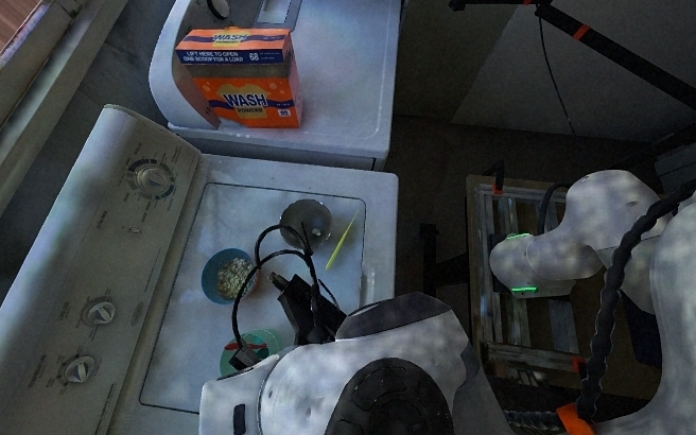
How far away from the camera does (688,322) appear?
0.157 m

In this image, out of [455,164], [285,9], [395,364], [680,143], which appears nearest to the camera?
[395,364]

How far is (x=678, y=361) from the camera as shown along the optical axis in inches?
6.65

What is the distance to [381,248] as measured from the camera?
25.52 inches

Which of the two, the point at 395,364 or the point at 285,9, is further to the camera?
the point at 285,9

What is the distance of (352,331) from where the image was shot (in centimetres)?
21.1

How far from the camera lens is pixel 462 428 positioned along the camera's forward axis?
188 millimetres

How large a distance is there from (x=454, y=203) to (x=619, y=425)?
1579 mm

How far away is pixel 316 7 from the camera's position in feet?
2.954

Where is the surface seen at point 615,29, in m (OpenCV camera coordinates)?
(1.176, -0.835, 1.161)

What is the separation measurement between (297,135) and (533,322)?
0.867 metres

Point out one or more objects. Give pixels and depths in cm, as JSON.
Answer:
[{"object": "blue bowl", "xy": [220, 257], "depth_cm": 58.1}, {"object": "dryer timer dial", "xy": [221, 3], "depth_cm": 72.7}, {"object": "orange detergent box", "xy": [230, 66], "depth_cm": 53.9}, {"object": "large washer dial", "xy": [151, 174], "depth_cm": 55.1}]

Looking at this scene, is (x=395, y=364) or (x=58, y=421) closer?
(x=395, y=364)

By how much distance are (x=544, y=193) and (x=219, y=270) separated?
3.251ft

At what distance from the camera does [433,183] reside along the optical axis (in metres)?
1.709

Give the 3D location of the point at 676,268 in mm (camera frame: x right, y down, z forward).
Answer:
(193, 30, 163)

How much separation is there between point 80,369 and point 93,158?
39.4cm

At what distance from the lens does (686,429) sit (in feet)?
0.516
